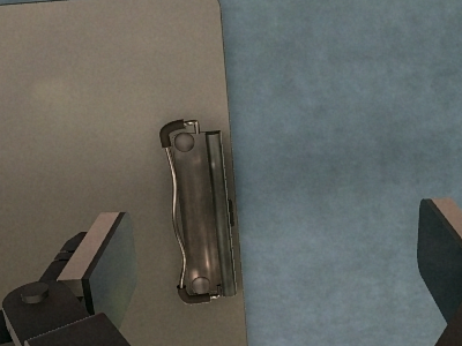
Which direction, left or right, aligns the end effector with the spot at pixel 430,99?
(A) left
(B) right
(B) right

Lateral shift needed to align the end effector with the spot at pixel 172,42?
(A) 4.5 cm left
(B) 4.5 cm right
(A) 4.5 cm left

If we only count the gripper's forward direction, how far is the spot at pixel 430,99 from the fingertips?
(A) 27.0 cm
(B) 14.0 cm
(B) 14.0 cm

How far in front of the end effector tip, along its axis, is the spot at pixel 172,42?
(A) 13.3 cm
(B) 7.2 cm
(A) 13.3 cm

